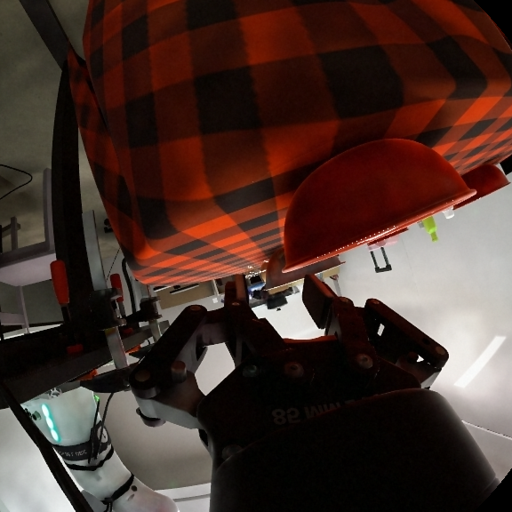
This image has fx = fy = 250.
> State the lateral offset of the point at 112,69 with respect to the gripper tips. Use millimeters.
Left 132 mm.
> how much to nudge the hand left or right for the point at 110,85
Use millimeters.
Left 134 mm.
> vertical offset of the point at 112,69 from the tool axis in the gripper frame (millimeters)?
Up 179 mm.
